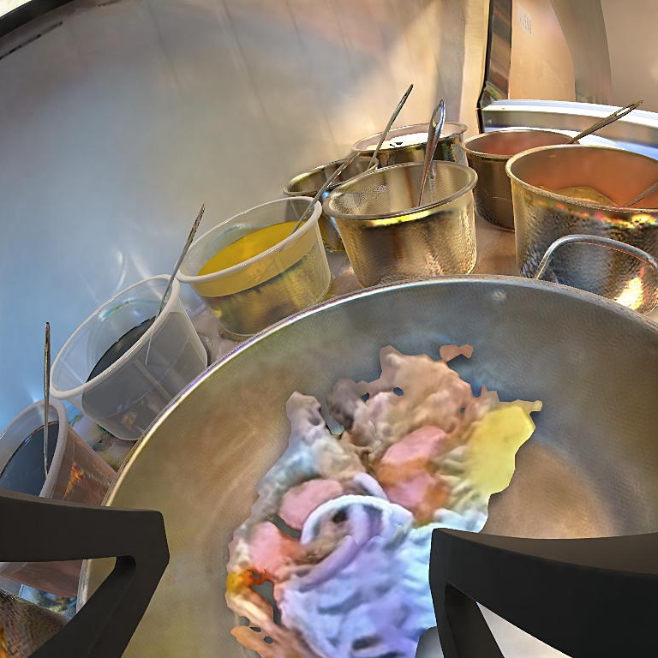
the point at (455,260) vertical alignment error from the tool axis, hand camera: up by 14 cm
side shift to align with the point at (143,324): left by 25 cm
lateral gap from the jaws to the point at (455,260): right by 11 cm
forward gap from the fingertips along the tool axis to the point at (455,260): 24 cm
axial distance tip to the point at (143,324): 30 cm
